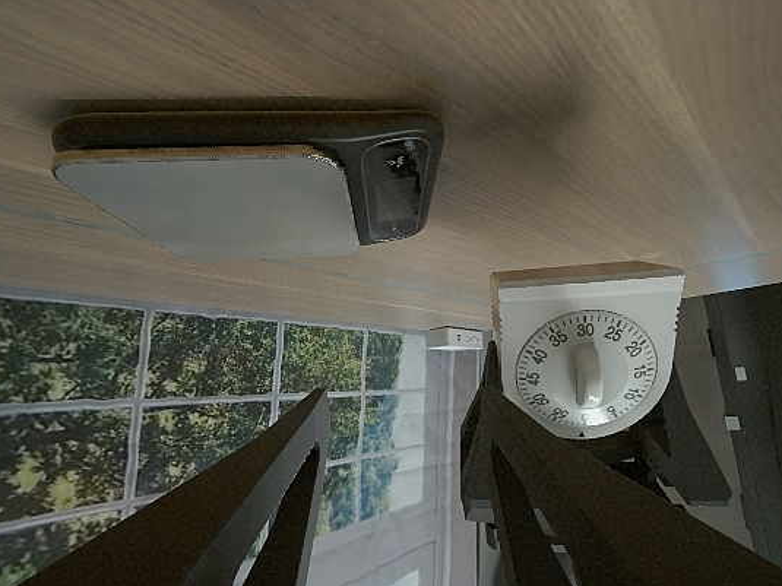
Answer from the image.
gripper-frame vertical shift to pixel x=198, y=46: Up 0.099 m.
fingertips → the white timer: 0.102 m.
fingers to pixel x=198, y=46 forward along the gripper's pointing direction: 0.106 m.
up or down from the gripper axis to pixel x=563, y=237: Down.
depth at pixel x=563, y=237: 0.390 m.
